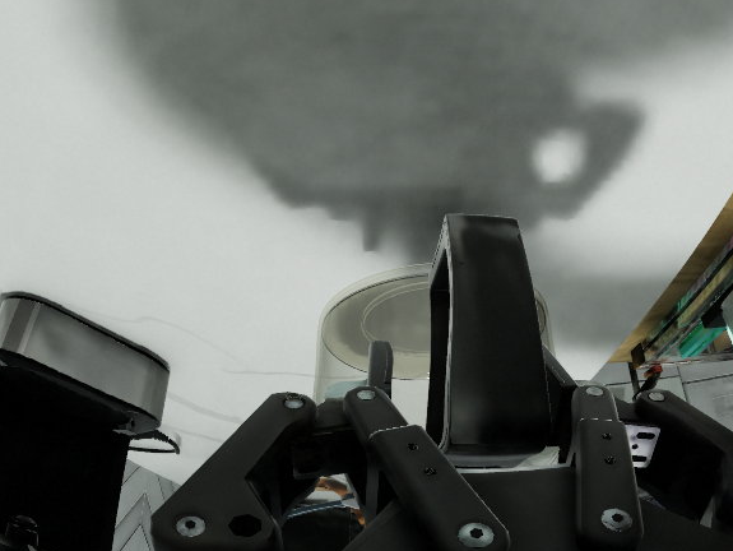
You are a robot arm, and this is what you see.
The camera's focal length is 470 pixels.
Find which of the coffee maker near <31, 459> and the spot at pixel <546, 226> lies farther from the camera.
The coffee maker near <31, 459>

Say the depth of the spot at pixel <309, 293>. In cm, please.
23.8 cm

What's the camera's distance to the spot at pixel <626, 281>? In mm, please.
224 mm

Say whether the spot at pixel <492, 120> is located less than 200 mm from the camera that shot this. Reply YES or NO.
YES

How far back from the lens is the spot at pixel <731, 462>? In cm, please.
7.9 cm

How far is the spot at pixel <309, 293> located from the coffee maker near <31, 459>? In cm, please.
29.3 cm

